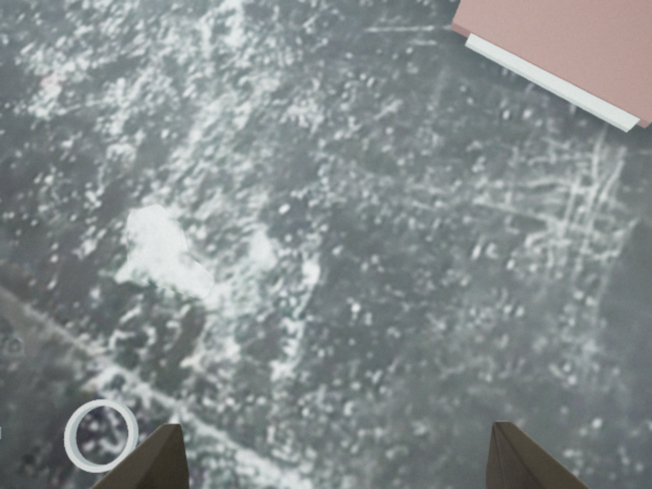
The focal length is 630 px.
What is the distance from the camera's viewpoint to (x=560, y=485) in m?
0.080

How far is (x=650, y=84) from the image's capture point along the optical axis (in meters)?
0.189

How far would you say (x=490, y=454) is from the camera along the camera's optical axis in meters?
0.105

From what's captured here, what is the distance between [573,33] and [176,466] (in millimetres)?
168

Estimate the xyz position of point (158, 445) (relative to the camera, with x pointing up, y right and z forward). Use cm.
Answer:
(-3.0, -2.5, 9.4)

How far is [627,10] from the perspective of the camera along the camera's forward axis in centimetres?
19.5

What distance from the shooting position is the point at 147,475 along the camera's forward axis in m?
0.085

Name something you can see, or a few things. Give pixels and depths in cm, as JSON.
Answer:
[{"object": "light grey ring", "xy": [71, 452], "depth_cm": 16.5}]

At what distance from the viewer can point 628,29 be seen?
0.636 feet

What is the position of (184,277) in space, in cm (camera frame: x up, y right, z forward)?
(-0.9, -4.0, 17.8)

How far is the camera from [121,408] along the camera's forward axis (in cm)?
16.7

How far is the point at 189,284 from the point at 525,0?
0.134 m

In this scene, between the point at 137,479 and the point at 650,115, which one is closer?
the point at 137,479

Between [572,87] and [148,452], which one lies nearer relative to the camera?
[148,452]

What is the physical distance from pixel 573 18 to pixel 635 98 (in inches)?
1.22

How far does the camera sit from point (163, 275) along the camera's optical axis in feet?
0.583
